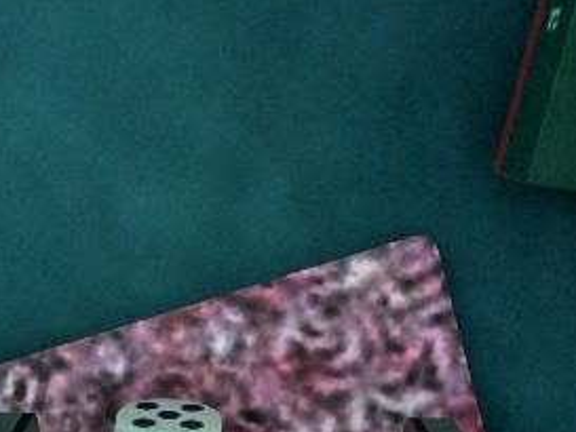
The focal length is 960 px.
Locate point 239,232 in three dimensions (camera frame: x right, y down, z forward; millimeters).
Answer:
(-8, 3, 164)

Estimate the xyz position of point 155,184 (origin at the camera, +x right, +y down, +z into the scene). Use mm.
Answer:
(-22, -5, 162)

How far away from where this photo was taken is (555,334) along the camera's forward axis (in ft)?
0.564

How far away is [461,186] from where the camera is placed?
16.6 cm

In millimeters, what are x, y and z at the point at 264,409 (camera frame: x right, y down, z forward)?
(-4, 34, 167)

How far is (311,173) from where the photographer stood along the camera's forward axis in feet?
0.538

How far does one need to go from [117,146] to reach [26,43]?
2.2 centimetres

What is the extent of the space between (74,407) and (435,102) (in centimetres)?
8.1

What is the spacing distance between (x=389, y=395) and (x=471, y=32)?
6.2 cm

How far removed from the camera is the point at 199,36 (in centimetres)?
15.9

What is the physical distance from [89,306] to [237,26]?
2.11 inches

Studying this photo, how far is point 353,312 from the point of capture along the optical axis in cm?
16.6

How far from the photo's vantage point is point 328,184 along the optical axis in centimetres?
16.4

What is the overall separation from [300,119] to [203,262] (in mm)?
29

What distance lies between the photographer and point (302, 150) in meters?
0.163

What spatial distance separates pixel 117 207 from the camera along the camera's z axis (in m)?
0.162

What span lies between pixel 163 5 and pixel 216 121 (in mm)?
20

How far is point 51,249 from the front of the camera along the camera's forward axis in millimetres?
162
